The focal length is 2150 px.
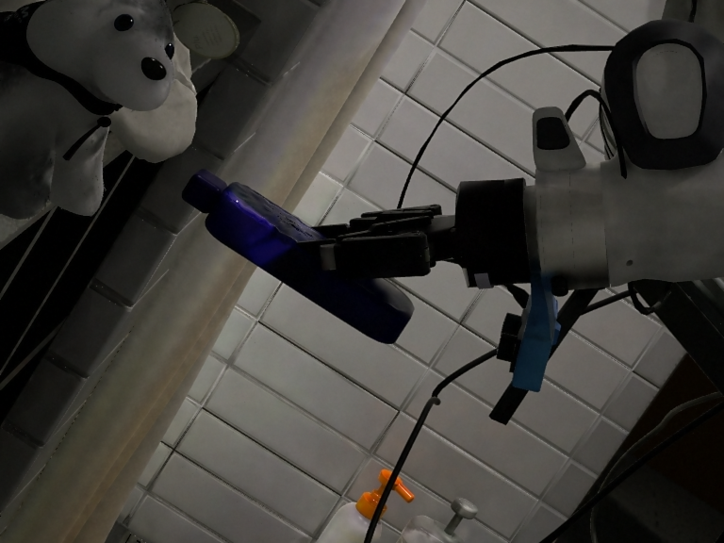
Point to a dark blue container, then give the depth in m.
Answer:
(358,301), 1.490 m

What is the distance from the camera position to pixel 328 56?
188.6cm

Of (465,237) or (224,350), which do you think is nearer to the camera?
(465,237)

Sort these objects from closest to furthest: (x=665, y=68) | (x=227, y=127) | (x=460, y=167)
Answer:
(x=665, y=68) < (x=227, y=127) < (x=460, y=167)

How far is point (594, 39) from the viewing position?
278.9 centimetres

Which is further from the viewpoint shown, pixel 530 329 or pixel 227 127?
pixel 227 127

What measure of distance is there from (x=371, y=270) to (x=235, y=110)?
33.5 centimetres

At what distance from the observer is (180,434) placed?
2976 mm

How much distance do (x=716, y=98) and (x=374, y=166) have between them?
1420 millimetres

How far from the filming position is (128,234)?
1779 millimetres

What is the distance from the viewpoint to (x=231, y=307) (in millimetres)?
2137

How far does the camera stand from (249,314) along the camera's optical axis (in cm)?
292.6

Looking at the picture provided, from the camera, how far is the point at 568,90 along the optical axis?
2.81m

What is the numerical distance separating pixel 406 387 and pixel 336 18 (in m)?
1.12

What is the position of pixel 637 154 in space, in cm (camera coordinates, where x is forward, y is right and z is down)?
(145.8, 18.7, -7.9)

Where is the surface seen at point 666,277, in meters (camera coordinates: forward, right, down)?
(1.477, 0.209, 0.004)

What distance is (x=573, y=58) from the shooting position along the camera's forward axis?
2.80 m

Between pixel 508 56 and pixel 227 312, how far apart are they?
0.81 metres
